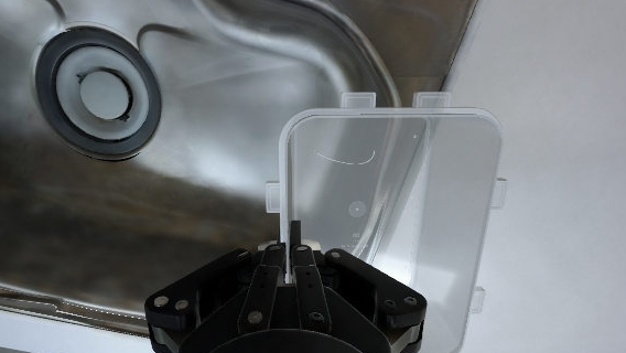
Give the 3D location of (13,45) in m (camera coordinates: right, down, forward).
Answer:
(-0.438, -0.191, 0.423)

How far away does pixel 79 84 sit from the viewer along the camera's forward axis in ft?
1.53

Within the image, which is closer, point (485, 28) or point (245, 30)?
point (485, 28)

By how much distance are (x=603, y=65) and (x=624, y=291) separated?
0.26 meters

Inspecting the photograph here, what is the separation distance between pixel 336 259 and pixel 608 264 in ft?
1.18

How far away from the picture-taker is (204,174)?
1.609ft

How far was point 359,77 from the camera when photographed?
42.2 cm

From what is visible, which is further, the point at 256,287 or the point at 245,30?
the point at 245,30

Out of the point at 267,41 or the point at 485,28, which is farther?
the point at 267,41

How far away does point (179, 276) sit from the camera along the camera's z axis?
0.40 m

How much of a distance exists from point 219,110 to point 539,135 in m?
0.40

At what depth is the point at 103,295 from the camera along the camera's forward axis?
34.8 centimetres

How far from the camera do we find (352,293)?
0.560 ft

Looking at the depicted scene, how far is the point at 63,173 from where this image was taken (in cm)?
46.9

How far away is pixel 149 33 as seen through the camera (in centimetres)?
42.4

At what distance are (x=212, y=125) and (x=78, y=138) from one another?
0.22 m

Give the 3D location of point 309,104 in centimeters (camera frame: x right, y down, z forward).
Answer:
(-0.7, -11.0, 46.3)
